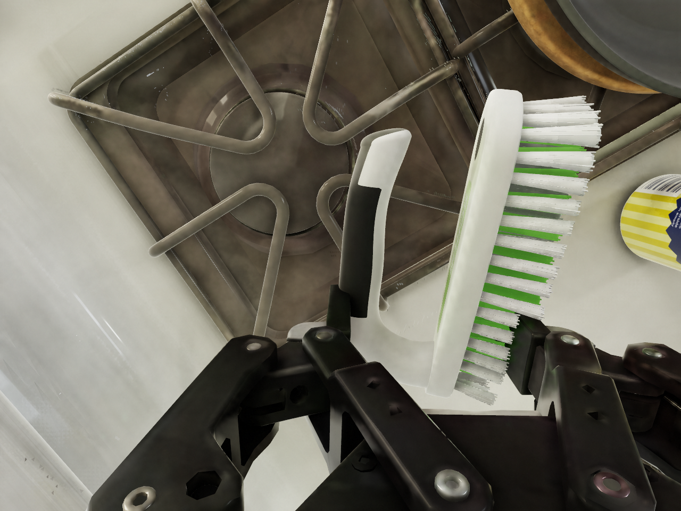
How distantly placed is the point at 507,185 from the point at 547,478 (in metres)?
0.073

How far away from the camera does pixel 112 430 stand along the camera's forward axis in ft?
0.848

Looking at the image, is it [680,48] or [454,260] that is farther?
[680,48]

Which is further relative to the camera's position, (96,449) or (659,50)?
(96,449)

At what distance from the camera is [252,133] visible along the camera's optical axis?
26.5 cm

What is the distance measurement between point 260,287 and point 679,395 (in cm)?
25.4

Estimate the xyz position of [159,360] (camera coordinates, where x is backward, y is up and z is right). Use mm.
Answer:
(-301, -73, -127)

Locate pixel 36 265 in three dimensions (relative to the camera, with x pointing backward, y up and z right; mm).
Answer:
(-266, -6, -188)

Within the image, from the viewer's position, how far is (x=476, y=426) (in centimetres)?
8.9

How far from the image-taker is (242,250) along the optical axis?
1.018 ft

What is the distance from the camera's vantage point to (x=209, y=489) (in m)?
0.072

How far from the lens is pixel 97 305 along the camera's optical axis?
28.5 centimetres

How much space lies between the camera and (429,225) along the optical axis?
0.307 meters

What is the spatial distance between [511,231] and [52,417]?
0.249 metres

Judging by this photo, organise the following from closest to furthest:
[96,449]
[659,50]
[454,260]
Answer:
[454,260] < [659,50] < [96,449]

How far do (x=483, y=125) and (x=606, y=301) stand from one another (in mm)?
237

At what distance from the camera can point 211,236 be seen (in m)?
0.300

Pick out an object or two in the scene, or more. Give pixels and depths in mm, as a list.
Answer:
- grate (201, 9): 222 mm
